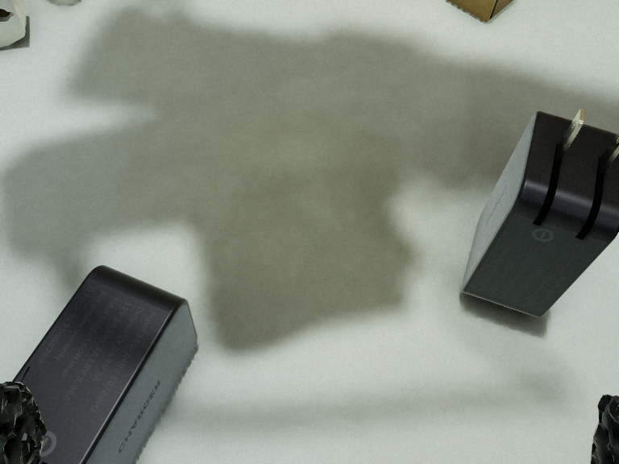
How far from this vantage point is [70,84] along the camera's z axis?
272 mm

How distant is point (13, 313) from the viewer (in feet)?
0.692

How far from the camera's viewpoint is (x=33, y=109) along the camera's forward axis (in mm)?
263

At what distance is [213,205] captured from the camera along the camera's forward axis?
0.240 m

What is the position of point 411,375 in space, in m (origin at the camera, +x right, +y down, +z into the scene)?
(0.035, 0.050, 0.207)

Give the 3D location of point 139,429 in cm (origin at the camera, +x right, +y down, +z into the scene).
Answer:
(-5.1, 5.9, 17.8)

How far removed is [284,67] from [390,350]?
5.81 inches

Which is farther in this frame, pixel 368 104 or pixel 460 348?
pixel 368 104

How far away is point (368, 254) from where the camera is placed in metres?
0.232

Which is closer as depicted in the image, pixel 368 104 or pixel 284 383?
pixel 284 383

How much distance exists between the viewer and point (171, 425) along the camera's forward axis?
19.3cm

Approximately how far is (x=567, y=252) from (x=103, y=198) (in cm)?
17.3

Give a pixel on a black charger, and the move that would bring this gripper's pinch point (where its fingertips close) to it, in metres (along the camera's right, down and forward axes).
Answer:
[517, 234], offset (0.063, -0.030, 0.083)

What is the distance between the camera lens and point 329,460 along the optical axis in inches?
7.49

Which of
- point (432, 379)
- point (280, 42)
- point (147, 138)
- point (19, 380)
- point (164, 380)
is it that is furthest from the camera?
point (280, 42)

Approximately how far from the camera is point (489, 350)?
0.700ft

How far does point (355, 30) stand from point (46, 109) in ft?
0.502

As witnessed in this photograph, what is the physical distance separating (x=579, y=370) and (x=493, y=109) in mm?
125
